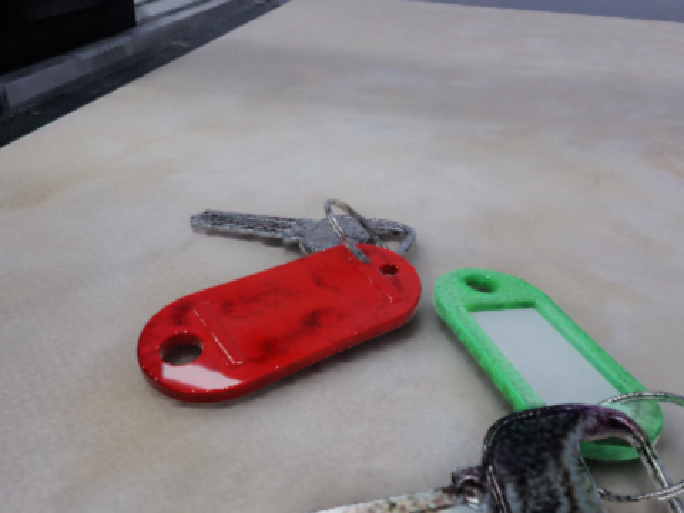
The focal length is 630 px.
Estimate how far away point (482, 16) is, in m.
0.44
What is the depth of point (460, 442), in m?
0.09
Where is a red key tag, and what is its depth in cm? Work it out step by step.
Location: (319, 304)
Edge pixels: (139, 370), (418, 277)
Apparent size = √((418 − 139)² + (370 − 277)²) = 294 px
Physical size ≈ 4.8 cm
Depth = focal length × physical size / apparent size = 630 × 4.8 / 294 = 10.3 cm
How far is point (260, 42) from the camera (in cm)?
31.7
